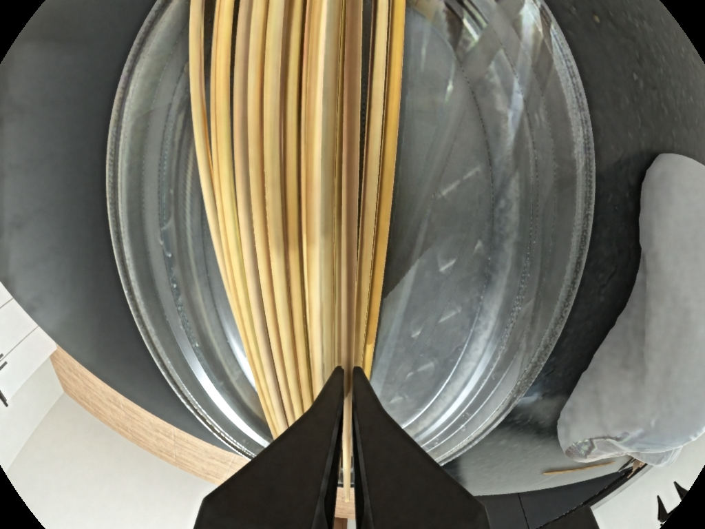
the bamboo skewer at [350, 57] depth (from camera)	5.8 centimeters
the surface at [48, 206] distance to camera	10.2 centimeters
the surface at [202, 100] distance to camera	6.9 centimeters
